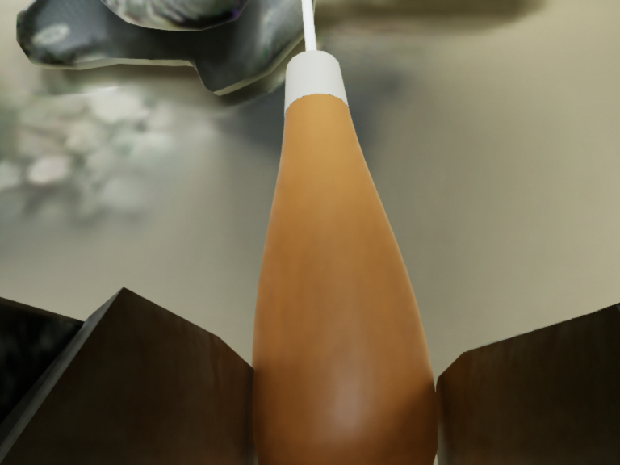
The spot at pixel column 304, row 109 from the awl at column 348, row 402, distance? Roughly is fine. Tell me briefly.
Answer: Somewhere around 2 in.
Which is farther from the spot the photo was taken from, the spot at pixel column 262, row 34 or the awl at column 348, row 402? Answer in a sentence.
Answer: I think the spot at pixel column 262, row 34.
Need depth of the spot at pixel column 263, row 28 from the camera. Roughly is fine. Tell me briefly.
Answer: About 9 in from the camera.
